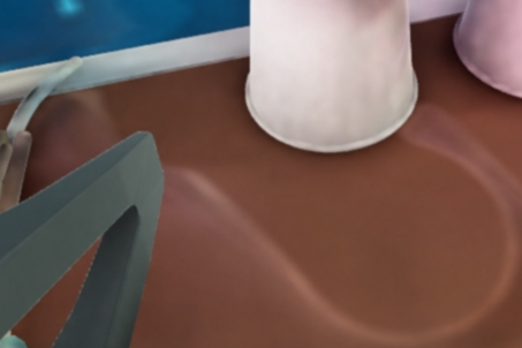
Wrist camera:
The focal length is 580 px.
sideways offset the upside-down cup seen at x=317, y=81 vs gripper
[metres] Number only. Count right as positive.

-0.013

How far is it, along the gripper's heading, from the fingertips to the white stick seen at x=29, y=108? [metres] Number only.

0.090

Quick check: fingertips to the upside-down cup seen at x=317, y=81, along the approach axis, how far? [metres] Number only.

0.076

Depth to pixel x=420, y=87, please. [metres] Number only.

0.242

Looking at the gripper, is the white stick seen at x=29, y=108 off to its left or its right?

left

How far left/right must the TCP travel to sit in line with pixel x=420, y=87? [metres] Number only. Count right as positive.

0.027

